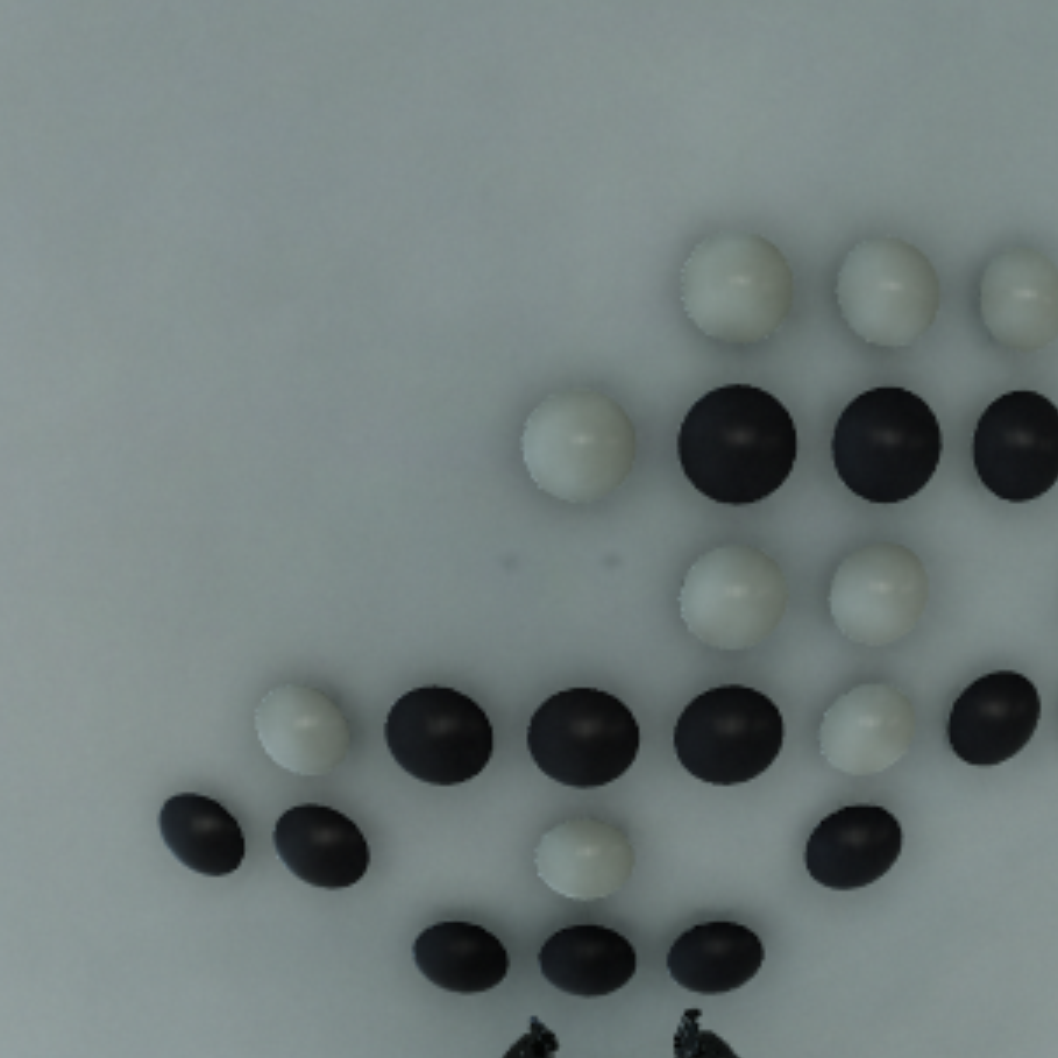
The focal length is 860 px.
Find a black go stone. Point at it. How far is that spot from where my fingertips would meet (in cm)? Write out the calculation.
Where the fingertips would meet: pixel (617, 1054), depth ≈ 10.7 cm
Black go stone: pixel (724, 438), depth ≈ 12.5 cm
Forward = object depth - fingertip depth = 12.5 - 10.7 = 1.8 cm
Right of the fingertips ≈ 1.6 cm
Down from the fingertips ≈ -9.0 cm
Distance = sqrt(forward^2 + right^2 + down^2) = sqrt(1.8^2 + 1.6^2 + (-9.0)^2) = 9.3 cm
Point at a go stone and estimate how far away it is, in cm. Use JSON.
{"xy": [560, 857], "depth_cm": 13.7}
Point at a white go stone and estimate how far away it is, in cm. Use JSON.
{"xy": [295, 728], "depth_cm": 13.2}
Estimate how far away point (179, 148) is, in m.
0.12
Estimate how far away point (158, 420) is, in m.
0.13
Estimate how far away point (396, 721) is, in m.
0.13
